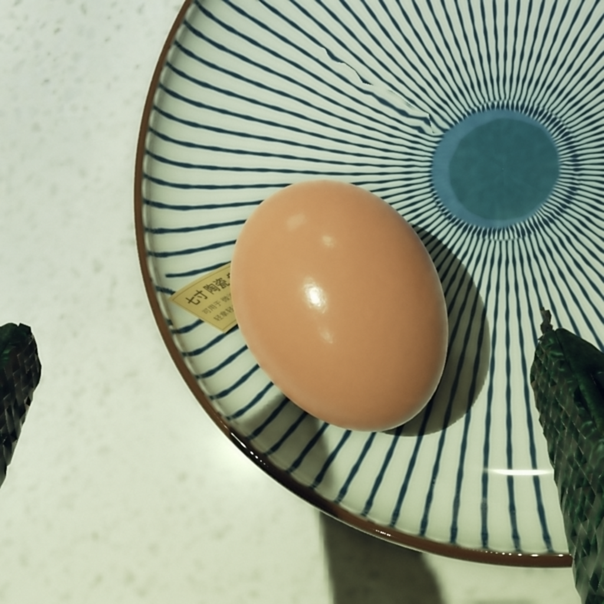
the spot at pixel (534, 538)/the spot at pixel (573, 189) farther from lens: The spot at pixel (573, 189)
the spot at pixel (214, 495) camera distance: 187 mm
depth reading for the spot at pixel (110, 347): 203 mm
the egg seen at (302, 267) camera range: 133 mm
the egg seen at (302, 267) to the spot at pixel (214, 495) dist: 83 mm
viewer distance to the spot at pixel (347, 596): 174 mm
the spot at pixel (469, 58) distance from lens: 182 mm
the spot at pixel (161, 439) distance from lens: 194 mm
